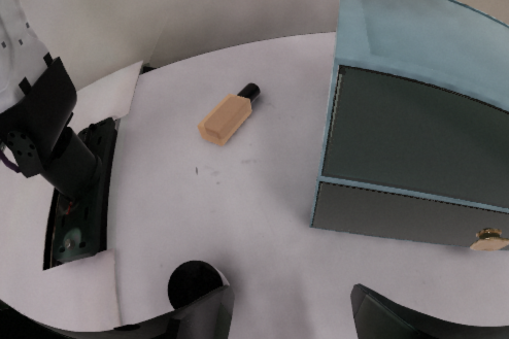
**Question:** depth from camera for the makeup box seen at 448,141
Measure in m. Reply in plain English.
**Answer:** The makeup box seen at 448,141 appears at a camera distance of 0.100 metres.

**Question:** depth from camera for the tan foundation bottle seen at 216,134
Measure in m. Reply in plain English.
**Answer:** The tan foundation bottle seen at 216,134 appears at a camera distance of 0.250 metres.

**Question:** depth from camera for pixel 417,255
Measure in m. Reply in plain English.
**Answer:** Pixel 417,255 appears at a camera distance of 0.204 metres.

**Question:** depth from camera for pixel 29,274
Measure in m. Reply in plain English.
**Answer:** Pixel 29,274 appears at a camera distance of 0.170 metres.

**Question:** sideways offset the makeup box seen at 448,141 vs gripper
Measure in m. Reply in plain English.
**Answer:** Laterally, the makeup box seen at 448,141 lies away from the gripper tips by 0.075 metres to the right.

